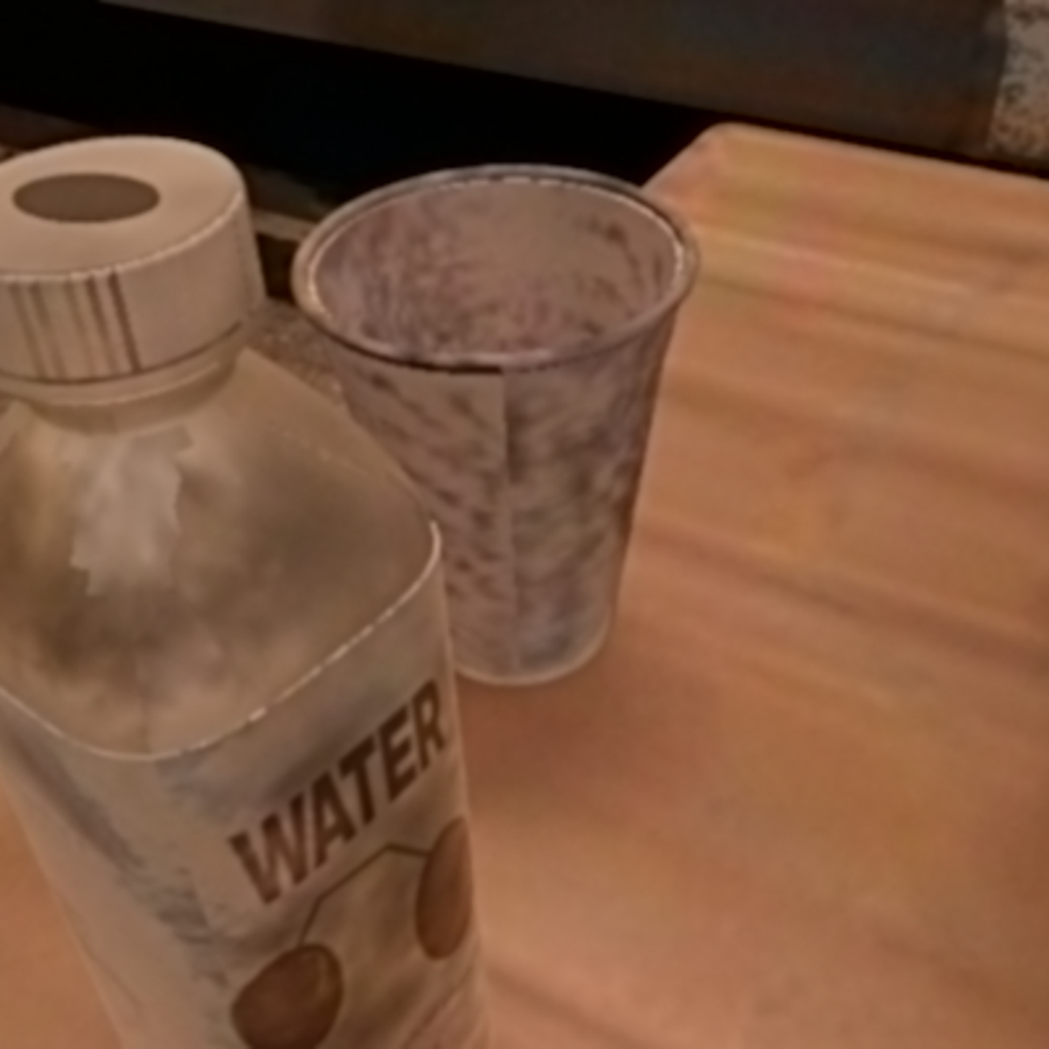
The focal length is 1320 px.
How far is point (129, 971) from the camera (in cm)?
20.0
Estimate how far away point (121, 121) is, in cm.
172.1
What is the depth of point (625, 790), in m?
0.345
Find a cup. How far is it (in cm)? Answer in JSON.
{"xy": [525, 428], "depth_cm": 30.0}
